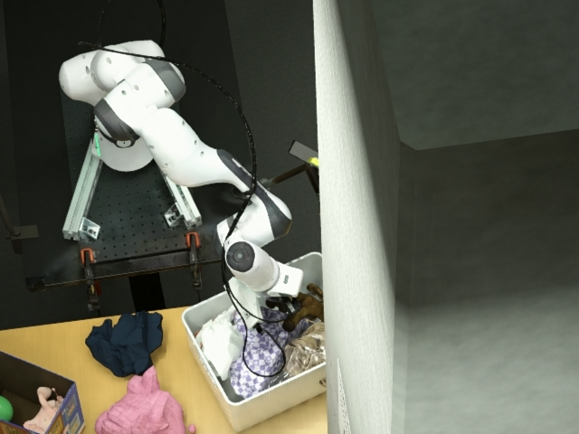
| lens-to-white basket at <242, 410> distance | 421 centimetres |
| measured depth of the dark blue cloth at <138, 330> | 435 centimetres |
| sensor-to-pixel <138, 307> distance | 473 centimetres |
| sensor-to-pixel <97, 97> distance | 429 centimetres |
